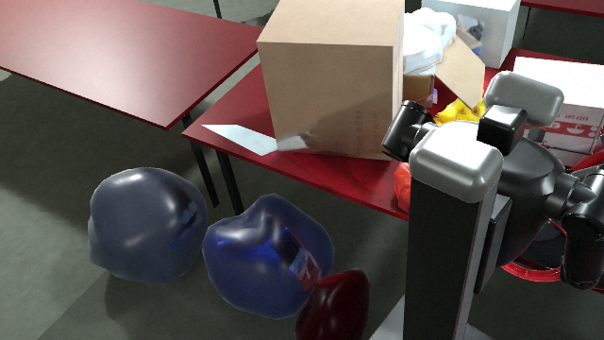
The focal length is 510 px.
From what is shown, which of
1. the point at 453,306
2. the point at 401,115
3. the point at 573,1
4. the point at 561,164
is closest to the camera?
the point at 561,164

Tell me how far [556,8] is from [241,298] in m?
2.24

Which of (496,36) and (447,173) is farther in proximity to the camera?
(496,36)

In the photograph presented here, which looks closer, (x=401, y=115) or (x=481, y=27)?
(x=401, y=115)

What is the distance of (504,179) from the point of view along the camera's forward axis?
42.43 inches

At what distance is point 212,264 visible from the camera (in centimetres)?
225.3

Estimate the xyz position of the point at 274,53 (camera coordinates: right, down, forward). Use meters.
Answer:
(-0.099, -0.416, 1.807)

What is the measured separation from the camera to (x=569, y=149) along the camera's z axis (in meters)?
1.85

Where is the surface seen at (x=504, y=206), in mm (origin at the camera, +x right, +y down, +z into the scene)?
(425, 76, 1064)

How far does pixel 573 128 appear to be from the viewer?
5.830 feet

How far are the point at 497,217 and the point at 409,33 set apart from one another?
1.31 metres

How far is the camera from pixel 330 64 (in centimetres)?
178.1

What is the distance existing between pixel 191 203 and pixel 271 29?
104.0 centimetres

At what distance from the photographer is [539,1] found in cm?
278.9

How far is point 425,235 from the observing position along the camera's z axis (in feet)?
3.59

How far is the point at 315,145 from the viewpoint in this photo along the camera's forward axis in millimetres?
2078

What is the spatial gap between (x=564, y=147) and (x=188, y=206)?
1.65 metres
